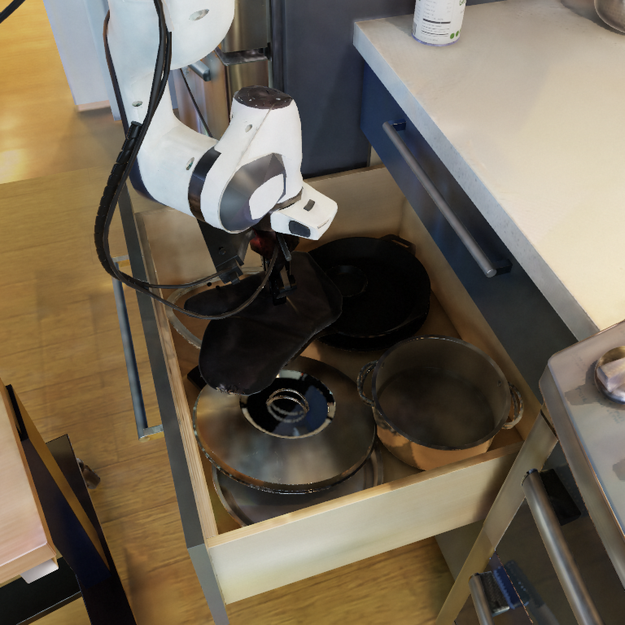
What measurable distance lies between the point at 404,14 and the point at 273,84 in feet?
0.78

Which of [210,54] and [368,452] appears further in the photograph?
[210,54]

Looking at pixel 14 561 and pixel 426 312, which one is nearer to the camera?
pixel 14 561

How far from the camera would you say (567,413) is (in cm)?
55.6

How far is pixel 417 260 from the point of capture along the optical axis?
125.4cm

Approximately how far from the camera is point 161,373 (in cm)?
81.1

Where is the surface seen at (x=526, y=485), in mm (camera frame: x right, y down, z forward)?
(219, 177, 654)

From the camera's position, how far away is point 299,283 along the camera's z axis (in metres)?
1.11

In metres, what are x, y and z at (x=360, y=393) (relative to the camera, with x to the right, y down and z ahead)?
(0.075, 0.128, 1.010)

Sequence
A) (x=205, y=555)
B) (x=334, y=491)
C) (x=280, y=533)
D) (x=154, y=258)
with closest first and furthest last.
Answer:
1. (x=205, y=555)
2. (x=280, y=533)
3. (x=334, y=491)
4. (x=154, y=258)

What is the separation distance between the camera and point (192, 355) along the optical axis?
1.15 m

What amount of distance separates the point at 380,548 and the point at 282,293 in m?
0.40

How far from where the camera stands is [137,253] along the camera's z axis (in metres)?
0.95

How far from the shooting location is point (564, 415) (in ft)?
1.84

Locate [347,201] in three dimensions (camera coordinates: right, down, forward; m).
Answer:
(0.069, -0.217, 1.247)

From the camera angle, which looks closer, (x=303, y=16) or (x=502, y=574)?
(x=502, y=574)

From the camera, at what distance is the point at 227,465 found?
3.000ft

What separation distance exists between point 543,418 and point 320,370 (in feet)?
1.56

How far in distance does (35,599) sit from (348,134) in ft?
3.40

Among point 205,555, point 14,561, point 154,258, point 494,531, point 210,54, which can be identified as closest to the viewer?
point 14,561

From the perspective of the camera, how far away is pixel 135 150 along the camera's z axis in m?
0.54

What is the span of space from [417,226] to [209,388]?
525 millimetres

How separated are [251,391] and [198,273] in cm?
40.5
